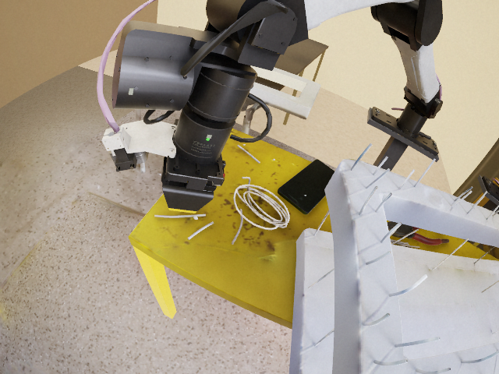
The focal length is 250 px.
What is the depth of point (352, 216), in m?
0.217
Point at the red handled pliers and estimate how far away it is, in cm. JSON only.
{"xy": [418, 236], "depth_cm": 41.9}
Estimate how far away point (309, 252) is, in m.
0.330
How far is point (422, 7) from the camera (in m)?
0.197
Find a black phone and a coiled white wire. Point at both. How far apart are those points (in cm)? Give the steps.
Black phone: at (302, 195), depth ≈ 43.8 cm
Coiled white wire: at (271, 201), depth ≈ 39.8 cm
Offset in the image plane ≈ 5.8 cm
Depth offset = 43.8 - 39.8 = 4.0 cm
Total distance = sqrt(offset in the image plane^2 + depth offset^2) = sqrt(5.8^2 + 4.0^2) = 7.0 cm
